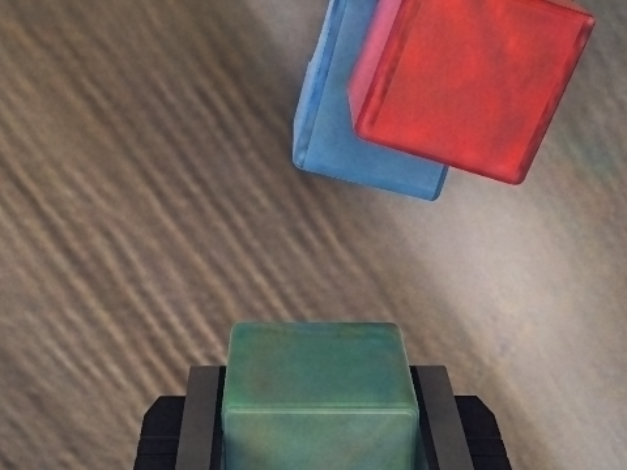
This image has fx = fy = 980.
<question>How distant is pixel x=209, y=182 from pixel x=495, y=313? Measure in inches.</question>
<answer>~3.0 in.</answer>
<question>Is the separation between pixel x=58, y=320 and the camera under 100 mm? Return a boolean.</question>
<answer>False</answer>
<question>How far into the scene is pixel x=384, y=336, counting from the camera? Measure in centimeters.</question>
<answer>~17.0 cm.</answer>
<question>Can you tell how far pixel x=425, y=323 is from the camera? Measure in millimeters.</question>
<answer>~240 mm.</answer>
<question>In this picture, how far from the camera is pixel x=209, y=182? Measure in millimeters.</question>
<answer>~225 mm.</answer>
